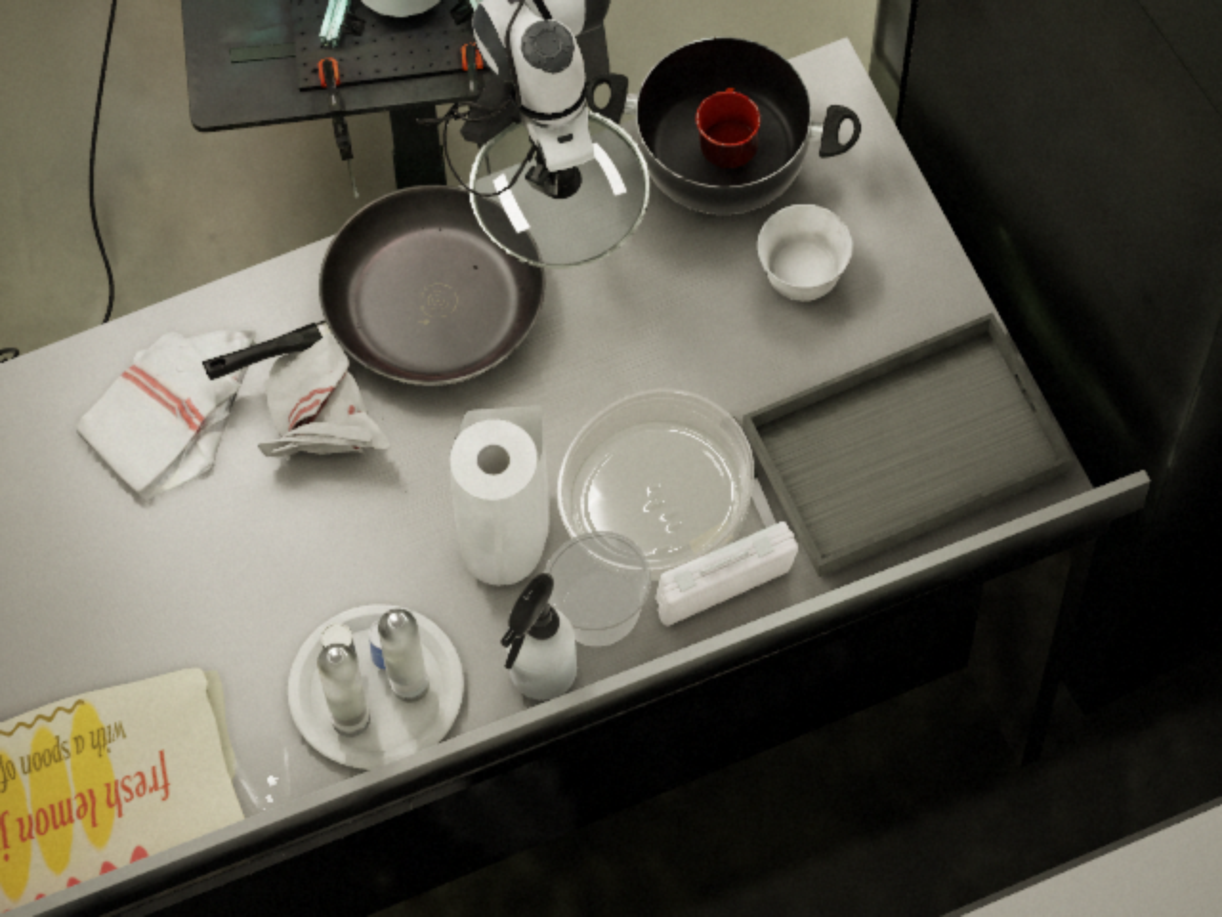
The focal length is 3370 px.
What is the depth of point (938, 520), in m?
4.498
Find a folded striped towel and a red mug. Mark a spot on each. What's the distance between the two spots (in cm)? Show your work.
Folded striped towel: at (146, 426), depth ≈ 458.7 cm
Red mug: at (736, 138), depth ≈ 478.0 cm
Offset in the image plane ≈ 90.8 cm
Depth offset = 478.0 - 458.7 = 19.3 cm
Distance = √(offset in the image plane² + depth offset²) = √(90.8² + 19.3²) = 92.8 cm
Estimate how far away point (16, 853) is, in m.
4.343
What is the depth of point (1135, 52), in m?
3.987
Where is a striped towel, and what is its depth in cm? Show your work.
Position in the image: (319, 390)
Edges: (279, 357), (327, 452)
Apparent size = √((327 - 279)² + (452 - 357)²) = 106 px
Actual size ≈ 15.0 cm
Depth = focal length · actual size / apparent size = 3370 · 15.0 / 106 = 476.9 cm
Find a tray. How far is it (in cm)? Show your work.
Position in the image: (980, 444)
Edges: (779, 497), (1034, 388)
Apparent size = √((1034 - 779)² + (497 - 388)²) = 277 px
Actual size ≈ 39.1 cm
Depth = focal length · actual size / apparent size = 3370 · 39.1 / 277 = 475.7 cm
